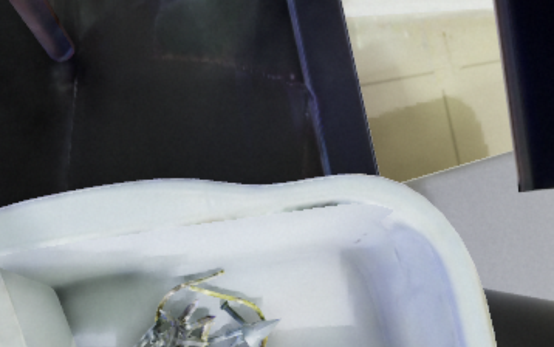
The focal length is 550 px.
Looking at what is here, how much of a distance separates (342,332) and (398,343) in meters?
0.025

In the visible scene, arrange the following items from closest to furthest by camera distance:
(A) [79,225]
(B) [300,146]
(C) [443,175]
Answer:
(A) [79,225], (B) [300,146], (C) [443,175]

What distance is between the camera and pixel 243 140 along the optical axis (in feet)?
0.881

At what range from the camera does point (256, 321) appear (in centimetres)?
24.6

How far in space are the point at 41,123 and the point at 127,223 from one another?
0.103 meters

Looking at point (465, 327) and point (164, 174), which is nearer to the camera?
point (465, 327)

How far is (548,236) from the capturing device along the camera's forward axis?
37.84 inches

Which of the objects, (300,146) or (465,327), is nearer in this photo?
(465,327)

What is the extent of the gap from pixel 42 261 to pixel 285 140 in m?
0.125

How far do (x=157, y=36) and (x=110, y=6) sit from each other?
0.089ft

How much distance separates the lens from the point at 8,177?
10.00 inches

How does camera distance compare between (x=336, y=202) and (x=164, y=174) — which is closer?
(x=336, y=202)

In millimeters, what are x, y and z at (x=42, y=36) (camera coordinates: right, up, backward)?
(-100, 59, -232)

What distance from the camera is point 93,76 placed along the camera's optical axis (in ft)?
0.867

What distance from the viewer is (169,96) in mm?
267

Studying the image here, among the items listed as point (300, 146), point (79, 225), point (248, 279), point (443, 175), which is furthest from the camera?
point (443, 175)

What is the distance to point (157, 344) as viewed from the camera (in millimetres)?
234

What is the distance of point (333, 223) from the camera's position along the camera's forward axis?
0.219 meters

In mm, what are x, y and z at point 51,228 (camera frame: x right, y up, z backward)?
(-78, -19, -185)

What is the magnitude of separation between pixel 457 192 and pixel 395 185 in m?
0.800

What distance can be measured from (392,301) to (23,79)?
0.650 ft

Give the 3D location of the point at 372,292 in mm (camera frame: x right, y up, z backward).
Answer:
(42, -52, -248)

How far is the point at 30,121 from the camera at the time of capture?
25.8cm
